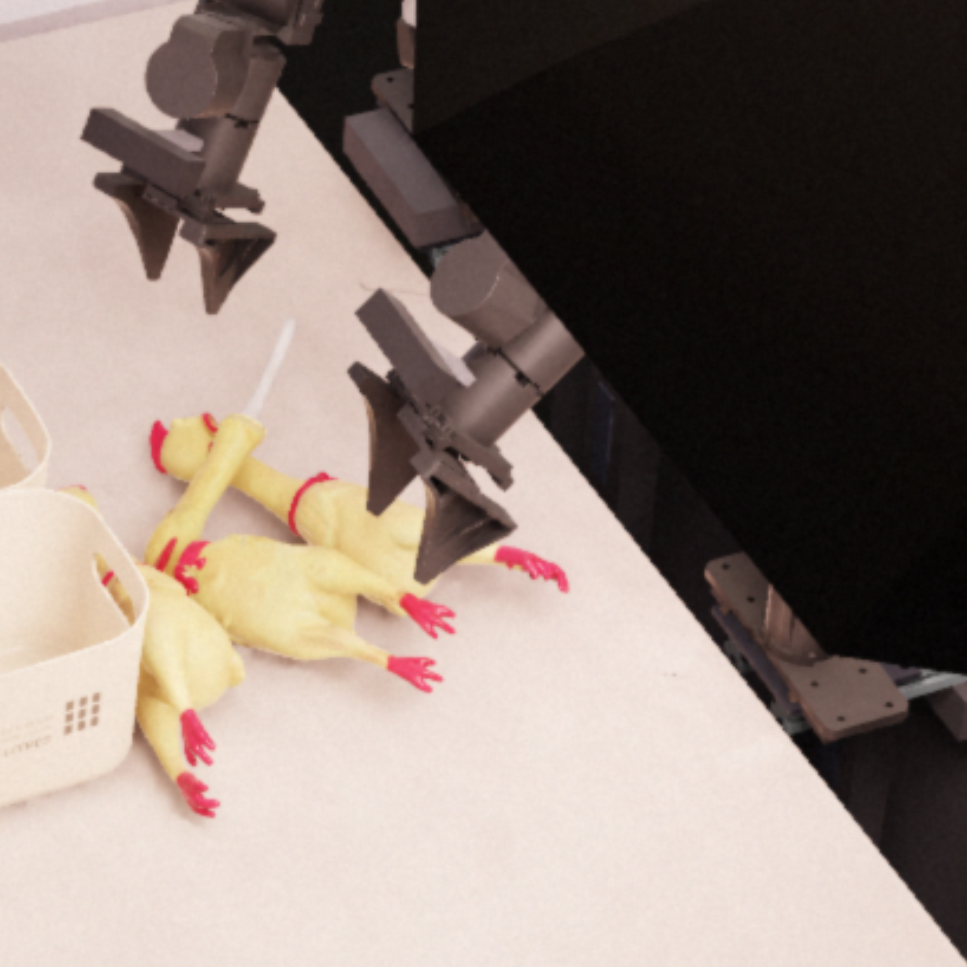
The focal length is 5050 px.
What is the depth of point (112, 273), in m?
4.038
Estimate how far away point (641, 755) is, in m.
3.653
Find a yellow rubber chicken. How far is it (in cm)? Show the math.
Pixel: (225, 578)
Edge pixels: (300, 659), (327, 548)
Size in pixels = sqrt((327 - 300)^2 + (659 - 548)^2) = 114 px
Actual size: about 8.3 cm
Depth = focal length * actual size / size in pixels = 5050 * 8.3 / 114 = 367.7 cm
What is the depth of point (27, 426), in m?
3.686
